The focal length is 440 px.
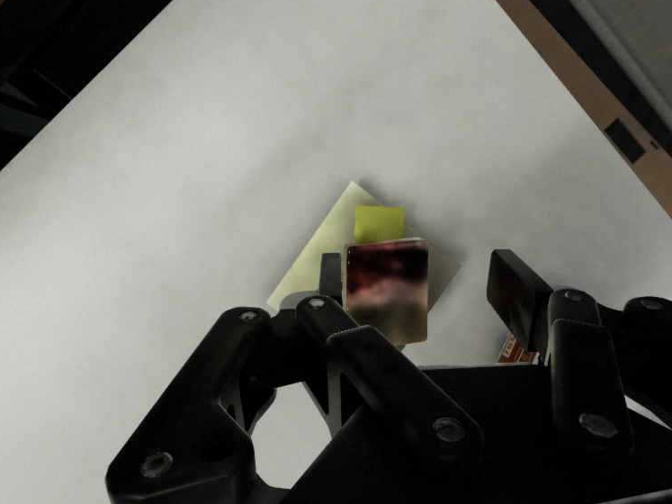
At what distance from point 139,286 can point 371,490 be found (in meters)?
0.188

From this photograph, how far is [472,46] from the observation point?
235 mm

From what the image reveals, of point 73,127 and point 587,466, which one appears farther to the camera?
point 73,127

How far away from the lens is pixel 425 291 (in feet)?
0.671

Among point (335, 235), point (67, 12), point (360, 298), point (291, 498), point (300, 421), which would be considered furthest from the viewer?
point (67, 12)

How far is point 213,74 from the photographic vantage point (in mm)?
219

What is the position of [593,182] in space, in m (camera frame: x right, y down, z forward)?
(0.150, -0.041, 0.253)

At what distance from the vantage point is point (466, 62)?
0.774ft

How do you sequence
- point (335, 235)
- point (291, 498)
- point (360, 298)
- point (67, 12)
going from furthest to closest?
point (67, 12) → point (335, 235) → point (360, 298) → point (291, 498)

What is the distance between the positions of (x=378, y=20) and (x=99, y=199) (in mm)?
168

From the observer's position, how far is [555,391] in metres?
0.083

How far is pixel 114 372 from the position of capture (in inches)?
8.93

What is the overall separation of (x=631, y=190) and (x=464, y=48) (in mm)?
130

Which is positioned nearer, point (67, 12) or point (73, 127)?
point (73, 127)

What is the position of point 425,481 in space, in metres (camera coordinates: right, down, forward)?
(0.015, 0.037, 0.071)

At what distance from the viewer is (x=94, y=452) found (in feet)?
0.754

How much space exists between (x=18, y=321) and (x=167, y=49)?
0.153m

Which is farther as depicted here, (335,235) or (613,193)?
(613,193)

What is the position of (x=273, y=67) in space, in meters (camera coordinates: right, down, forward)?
(-0.031, -0.093, 0.222)

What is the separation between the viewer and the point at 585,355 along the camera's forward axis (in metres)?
0.091

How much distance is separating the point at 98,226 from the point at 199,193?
51 millimetres

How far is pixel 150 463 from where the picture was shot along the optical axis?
73 millimetres

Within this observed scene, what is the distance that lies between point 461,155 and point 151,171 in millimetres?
163
